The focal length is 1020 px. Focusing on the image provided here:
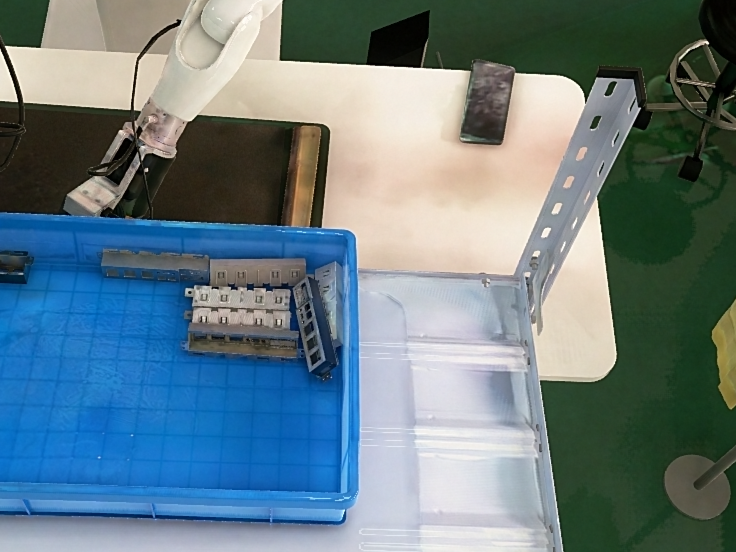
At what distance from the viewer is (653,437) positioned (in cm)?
221.6

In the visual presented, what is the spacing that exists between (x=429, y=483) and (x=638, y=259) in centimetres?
149.3

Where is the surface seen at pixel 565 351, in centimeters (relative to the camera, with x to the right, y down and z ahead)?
(30.1, 11.5, 156.7)

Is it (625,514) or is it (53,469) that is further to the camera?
(625,514)

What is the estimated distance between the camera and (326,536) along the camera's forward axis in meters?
1.042

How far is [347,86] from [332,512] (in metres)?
0.954

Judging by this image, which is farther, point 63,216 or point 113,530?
point 63,216

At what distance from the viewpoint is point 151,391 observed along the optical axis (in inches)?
44.27

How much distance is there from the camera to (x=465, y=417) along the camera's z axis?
1.147m

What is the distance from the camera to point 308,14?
274.4cm

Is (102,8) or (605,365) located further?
(102,8)

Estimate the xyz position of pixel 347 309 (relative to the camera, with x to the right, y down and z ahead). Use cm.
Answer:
(-2.3, 3.8, 116.6)

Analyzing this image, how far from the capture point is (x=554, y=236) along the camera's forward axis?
1.190 meters

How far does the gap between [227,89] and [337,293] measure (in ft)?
2.267

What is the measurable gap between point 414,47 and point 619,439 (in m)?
0.981

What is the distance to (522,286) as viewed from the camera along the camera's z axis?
1.257 metres

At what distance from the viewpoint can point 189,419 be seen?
1.107 metres
